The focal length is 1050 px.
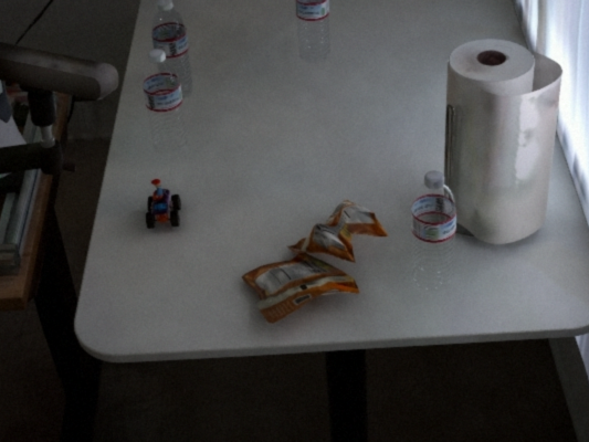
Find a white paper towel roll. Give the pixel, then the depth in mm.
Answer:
[493, 136], 1491 mm

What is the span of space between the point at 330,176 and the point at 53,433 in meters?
0.991

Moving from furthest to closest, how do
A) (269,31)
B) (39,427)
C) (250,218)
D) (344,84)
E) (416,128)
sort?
(39,427), (269,31), (344,84), (416,128), (250,218)

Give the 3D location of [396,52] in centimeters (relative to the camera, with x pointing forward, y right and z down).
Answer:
(208.8, 20.1, -33.4)

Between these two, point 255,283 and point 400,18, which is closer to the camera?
point 255,283

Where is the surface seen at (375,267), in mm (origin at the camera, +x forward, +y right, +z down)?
(1616, 124, 72)

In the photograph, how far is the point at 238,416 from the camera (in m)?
2.364

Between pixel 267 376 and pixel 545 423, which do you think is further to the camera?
pixel 267 376

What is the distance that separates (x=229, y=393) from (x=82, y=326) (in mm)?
903

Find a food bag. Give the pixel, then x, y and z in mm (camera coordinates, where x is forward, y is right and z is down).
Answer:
(301, 281), at (1555, 10, 89)

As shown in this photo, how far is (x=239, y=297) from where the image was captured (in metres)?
1.585

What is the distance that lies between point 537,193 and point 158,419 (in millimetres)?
1146

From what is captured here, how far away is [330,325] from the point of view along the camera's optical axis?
60.21 inches

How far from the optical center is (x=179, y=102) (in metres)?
1.810

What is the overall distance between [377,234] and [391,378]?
0.895 meters

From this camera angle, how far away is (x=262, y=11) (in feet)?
7.372

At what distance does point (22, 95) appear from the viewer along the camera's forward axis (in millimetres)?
2061

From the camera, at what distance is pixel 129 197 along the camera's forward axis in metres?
1.788

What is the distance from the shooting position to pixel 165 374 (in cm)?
247.4

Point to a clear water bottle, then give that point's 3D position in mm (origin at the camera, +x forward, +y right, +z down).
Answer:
[312,12], at (1993, 33, -394)

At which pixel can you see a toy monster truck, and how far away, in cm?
(160, 206), 169.2 cm
